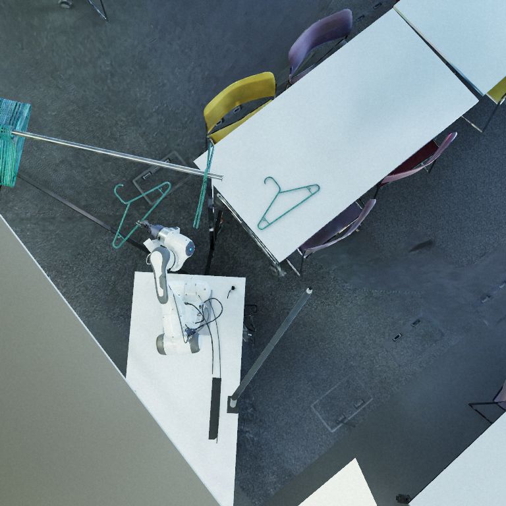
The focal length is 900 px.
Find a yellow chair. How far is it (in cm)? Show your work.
Location: (212, 112)
Opposite edges: (205, 127), (273, 75)
Span in pixels = sqrt((273 - 205)^2 + (127 - 75)^2) = 86 px
Real span: about 49.6 cm
Depth = focal length * real span / span in pixels = 900 * 49.6 / 86 = 519.1 cm
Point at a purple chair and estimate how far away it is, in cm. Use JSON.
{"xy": [353, 216], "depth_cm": 530.1}
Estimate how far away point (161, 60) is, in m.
5.928
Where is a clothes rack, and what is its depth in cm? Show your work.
Location: (41, 137)
Opposite edges: (11, 131), (204, 173)
Span in pixels = sqrt((204 - 11)^2 + (173 - 131)^2) = 198 px
Real span: about 90.1 cm
Depth = focal length * real span / span in pixels = 900 * 90.1 / 198 = 409.5 cm
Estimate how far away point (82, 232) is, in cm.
564.8
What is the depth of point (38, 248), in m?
5.615
